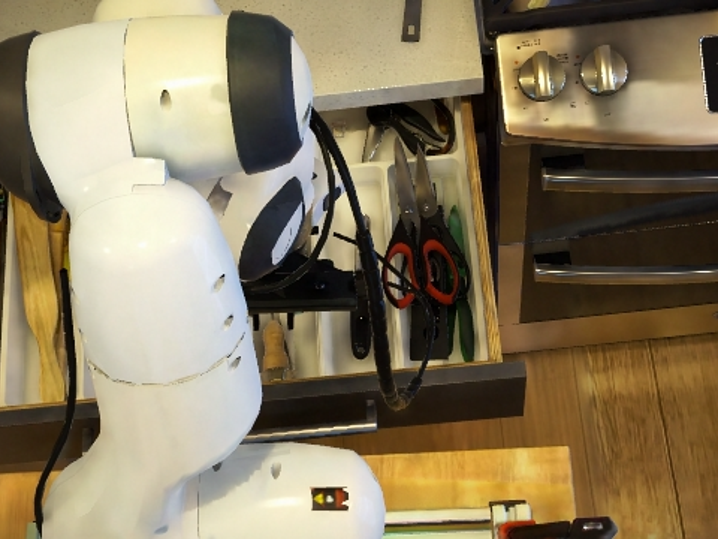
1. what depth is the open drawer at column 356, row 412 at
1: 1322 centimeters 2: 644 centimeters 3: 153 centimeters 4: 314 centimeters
3
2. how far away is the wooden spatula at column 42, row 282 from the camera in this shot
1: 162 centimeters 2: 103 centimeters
1
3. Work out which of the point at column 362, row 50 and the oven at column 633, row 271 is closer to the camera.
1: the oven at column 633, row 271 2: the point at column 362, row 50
2
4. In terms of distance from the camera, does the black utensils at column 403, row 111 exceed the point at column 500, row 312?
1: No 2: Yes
1
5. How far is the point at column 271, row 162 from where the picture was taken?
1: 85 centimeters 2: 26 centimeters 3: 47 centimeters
1
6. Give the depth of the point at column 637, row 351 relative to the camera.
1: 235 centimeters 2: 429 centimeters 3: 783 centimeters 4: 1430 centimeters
1
